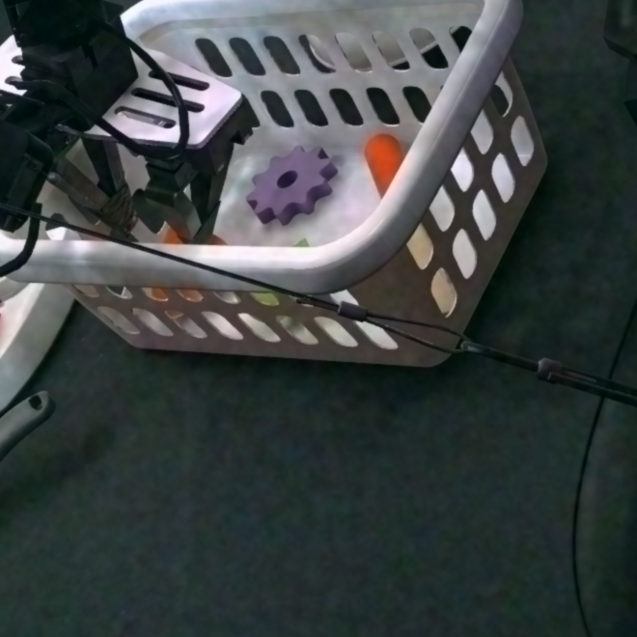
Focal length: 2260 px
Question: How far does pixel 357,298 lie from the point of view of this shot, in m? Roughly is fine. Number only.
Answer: 1.08

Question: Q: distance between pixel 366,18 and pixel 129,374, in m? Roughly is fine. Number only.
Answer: 0.24

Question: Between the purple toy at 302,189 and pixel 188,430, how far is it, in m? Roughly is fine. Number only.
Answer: 0.16

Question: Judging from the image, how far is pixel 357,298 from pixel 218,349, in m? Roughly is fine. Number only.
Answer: 0.14

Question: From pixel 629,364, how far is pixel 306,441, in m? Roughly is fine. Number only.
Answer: 0.17

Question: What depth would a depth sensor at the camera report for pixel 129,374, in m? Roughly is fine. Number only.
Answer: 1.24

